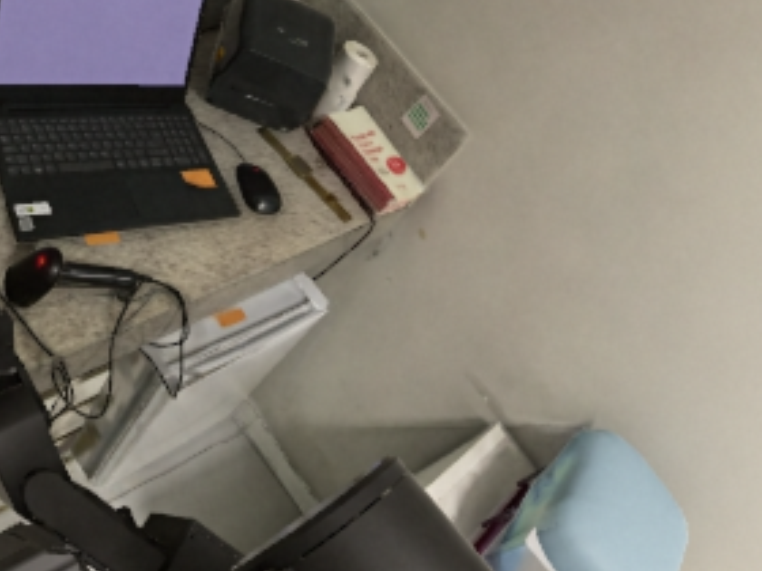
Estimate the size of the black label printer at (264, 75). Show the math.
True size ≈ 23.3 cm
Endpoints: (247, 119), (295, 0)
Size in the image = √((295 - 247)² + (119 - 0)²) = 128 px
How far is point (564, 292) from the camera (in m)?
1.145
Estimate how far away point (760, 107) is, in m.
0.881
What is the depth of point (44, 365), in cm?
72.2
